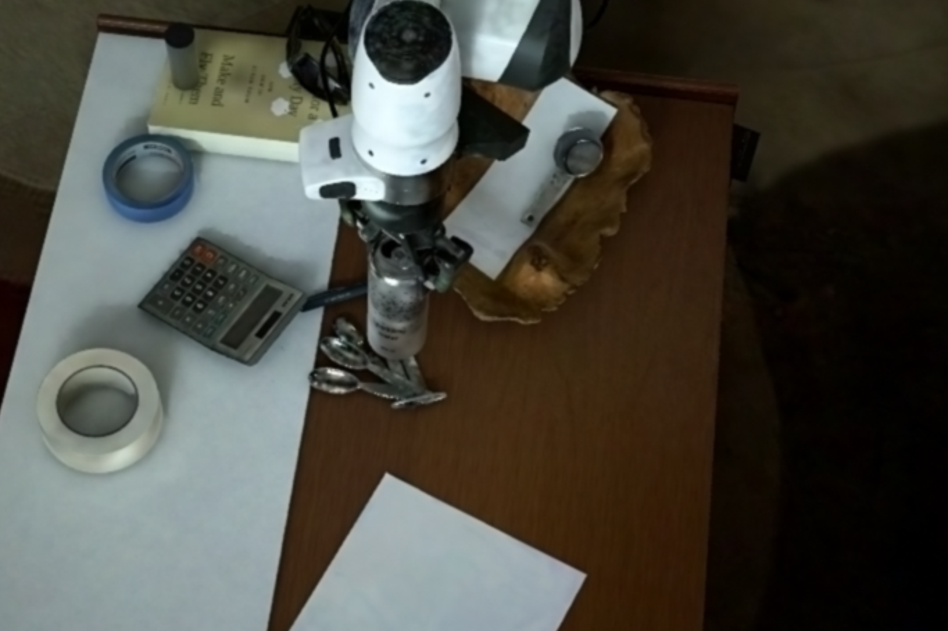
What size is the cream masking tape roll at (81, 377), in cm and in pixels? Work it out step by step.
Actual size ≈ 11.6 cm
Opposite edges: (40, 425), (159, 395)
Size in pixels = √((159 − 40)² + (425 − 395)²) = 123 px
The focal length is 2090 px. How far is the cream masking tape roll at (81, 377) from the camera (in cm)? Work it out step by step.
Depth = focal length × actual size / size in pixels = 2090 × 11.6 / 123 = 197.1 cm
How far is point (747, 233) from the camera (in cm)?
263.3
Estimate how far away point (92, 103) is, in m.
2.23
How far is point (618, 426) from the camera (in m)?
2.04
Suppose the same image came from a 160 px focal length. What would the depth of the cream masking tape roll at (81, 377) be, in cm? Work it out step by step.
Depth = focal length × actual size / size in pixels = 160 × 11.6 / 123 = 15.1 cm
